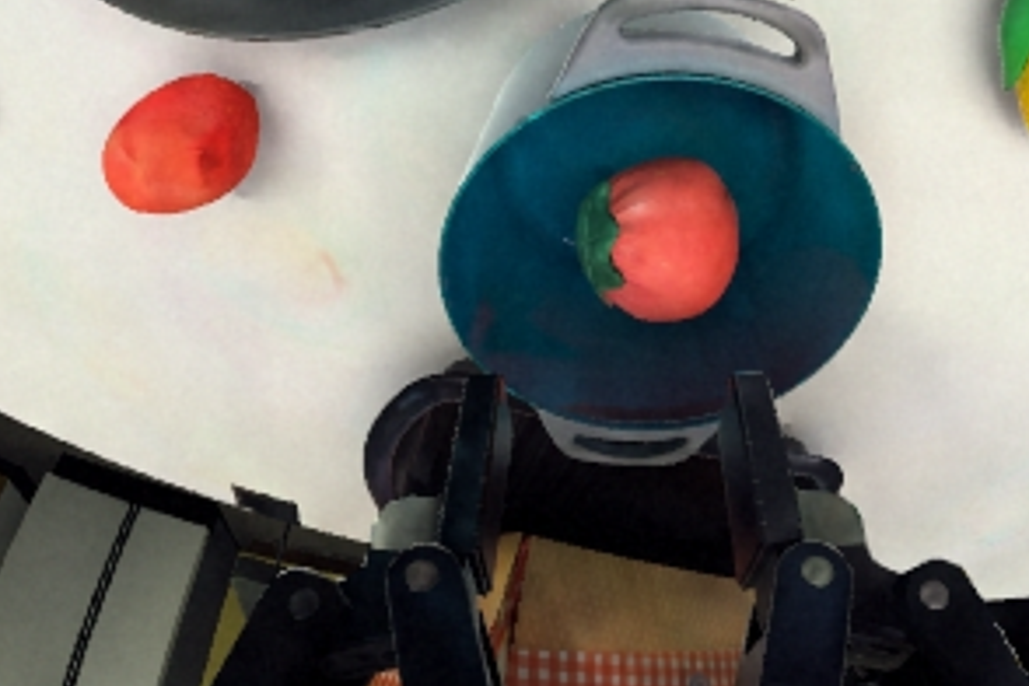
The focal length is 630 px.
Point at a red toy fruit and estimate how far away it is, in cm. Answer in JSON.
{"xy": [684, 225], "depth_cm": 18.6}
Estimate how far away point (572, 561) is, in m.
0.29
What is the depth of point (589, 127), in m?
0.21
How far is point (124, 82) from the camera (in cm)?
19.0
